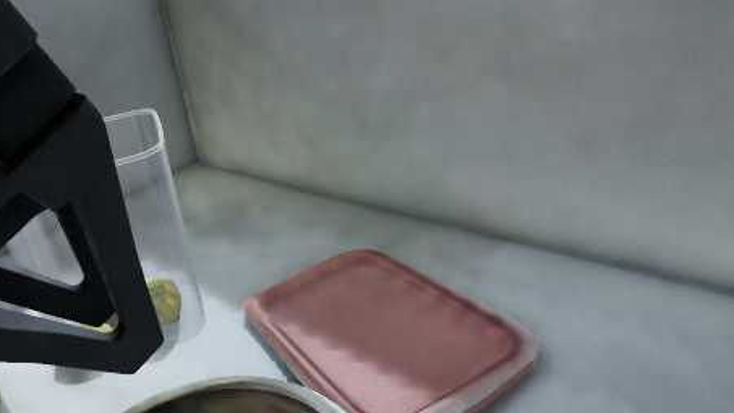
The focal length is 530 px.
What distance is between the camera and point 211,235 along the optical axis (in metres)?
0.319

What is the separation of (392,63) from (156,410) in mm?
208

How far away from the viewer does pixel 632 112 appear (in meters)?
0.246

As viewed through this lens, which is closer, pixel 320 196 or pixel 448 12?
pixel 448 12

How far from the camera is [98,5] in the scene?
34.0cm

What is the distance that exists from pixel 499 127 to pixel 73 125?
21.7cm

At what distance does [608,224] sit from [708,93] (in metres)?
0.062

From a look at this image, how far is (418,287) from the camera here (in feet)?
0.836

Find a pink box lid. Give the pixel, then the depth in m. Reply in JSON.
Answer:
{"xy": [379, 336], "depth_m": 0.225}

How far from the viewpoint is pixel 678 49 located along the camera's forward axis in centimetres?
23.0

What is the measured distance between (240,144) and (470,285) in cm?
21.2

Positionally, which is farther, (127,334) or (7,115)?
(127,334)

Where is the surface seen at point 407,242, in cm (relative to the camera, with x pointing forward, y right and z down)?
(29.9, 1.4, 2.0)

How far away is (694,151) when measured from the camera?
241 millimetres

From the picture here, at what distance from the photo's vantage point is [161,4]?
38.2cm

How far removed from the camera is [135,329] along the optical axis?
13.3 centimetres

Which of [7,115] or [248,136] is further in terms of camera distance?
[248,136]

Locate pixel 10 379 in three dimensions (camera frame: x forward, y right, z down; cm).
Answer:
(20.5, -16.4, 8.1)
